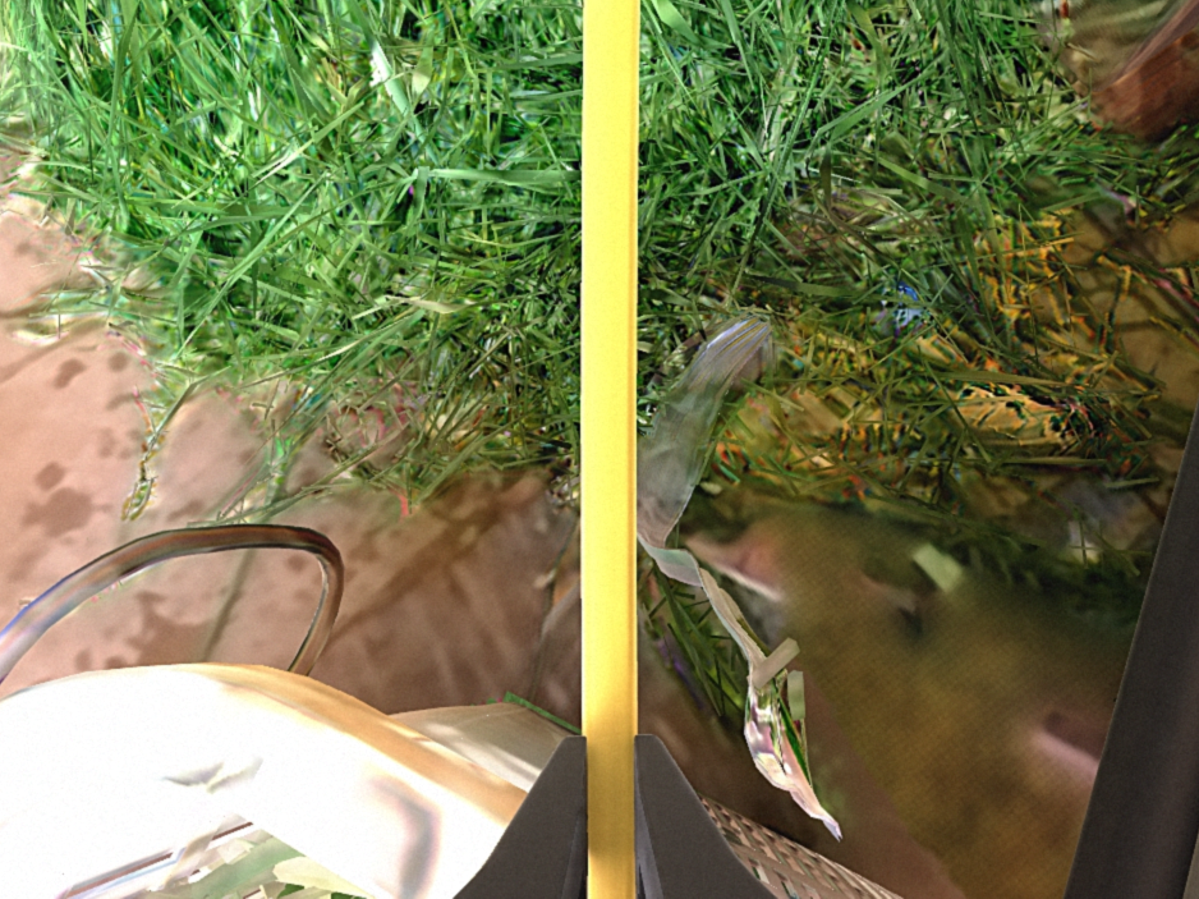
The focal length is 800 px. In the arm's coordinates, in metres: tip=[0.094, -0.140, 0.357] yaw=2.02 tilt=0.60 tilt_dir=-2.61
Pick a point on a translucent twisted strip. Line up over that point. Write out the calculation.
Translucent twisted strip: pixel (768, 735)
Where the gripper would land: (648, 665)
Offset right in the image ~ 0.033 m
Offset up in the image ~ -0.006 m
Image right, in the arm's axes = (cos(yaw), sin(yaw)) = (cos(2.02), sin(2.02)) = (-0.434, 0.901)
Image up, in the arm's axes = (-sin(yaw), cos(yaw)) = (-0.901, -0.434)
Move = offset right * image right + offset up * image up = 0.033 * (-0.434, 0.901) + (-0.006) * (-0.901, -0.434) = (-0.009, 0.032) m
New position = tip + move = (0.094, -0.140) + (-0.009, 0.032) = (0.085, -0.108) m
Length of the move = sqrt((-0.009)**2 + 0.032**2) = 0.033 m
Lined up before moving (within 0.02 m)? 0.033 >= 0.02, so no
